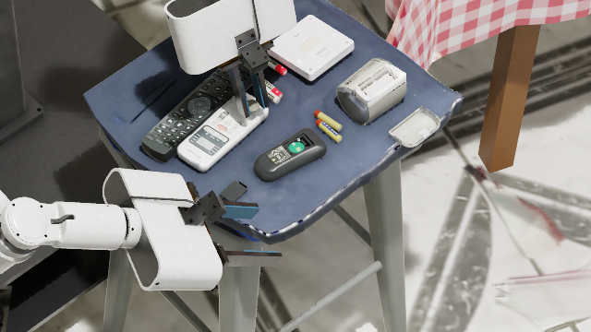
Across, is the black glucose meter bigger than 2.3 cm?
Yes.
